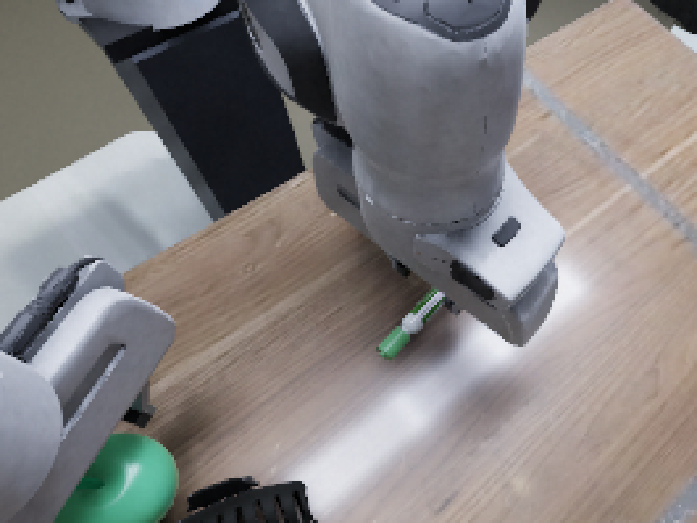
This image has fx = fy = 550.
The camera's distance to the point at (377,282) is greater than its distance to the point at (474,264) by eight inches.
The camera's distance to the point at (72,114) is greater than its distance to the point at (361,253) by fifty-one inches.
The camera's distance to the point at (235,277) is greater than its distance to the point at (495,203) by nine inches.
